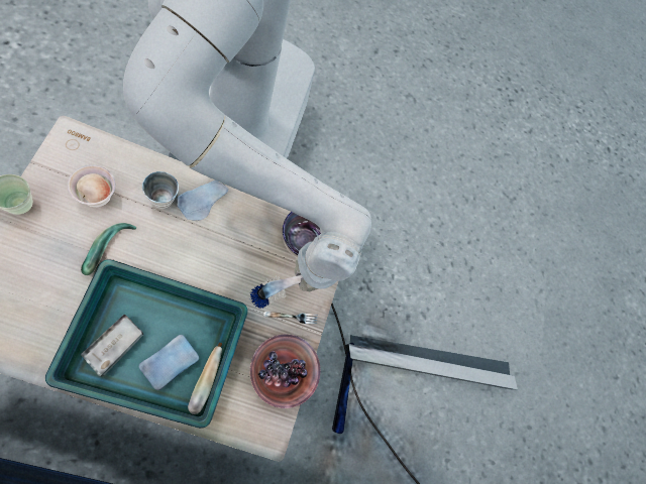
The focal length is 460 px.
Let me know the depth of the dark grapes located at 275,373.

about 102.1 centimeters

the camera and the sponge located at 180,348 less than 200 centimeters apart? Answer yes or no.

yes

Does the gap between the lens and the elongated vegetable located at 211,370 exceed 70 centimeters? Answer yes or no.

yes

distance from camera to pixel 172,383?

about 99.6 centimeters

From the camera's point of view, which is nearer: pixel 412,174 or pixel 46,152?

pixel 46,152

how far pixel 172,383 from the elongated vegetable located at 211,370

about 8.9 centimeters

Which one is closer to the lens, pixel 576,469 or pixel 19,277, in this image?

pixel 19,277

